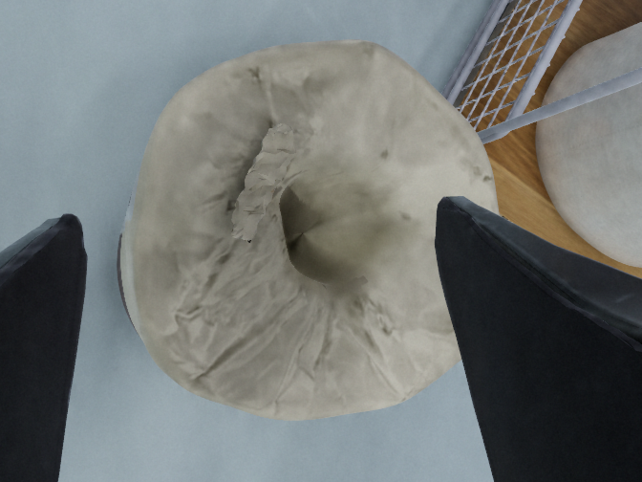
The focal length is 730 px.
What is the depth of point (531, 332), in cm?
10.5
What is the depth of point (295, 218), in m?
0.230
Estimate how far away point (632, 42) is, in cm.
30.1
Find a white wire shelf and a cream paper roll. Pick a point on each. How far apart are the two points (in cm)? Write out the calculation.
White wire shelf: pixel (465, 60), depth ≈ 34.9 cm
Cream paper roll: pixel (322, 307), depth ≈ 20.6 cm
Gap in the image plane ≈ 12.6 cm
Depth gap = 34.9 - 20.6 = 14.3 cm
Distance = √(gap in the image plane² + depth gap²) = √(12.6² + 14.3²) = 19.1 cm
